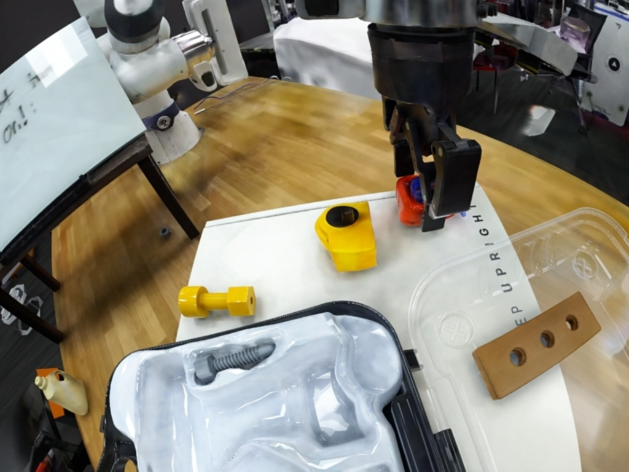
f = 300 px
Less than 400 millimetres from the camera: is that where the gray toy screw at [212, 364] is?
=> yes
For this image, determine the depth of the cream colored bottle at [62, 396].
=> roughly 281 millimetres
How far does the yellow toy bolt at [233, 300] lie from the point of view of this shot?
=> roughly 242 millimetres
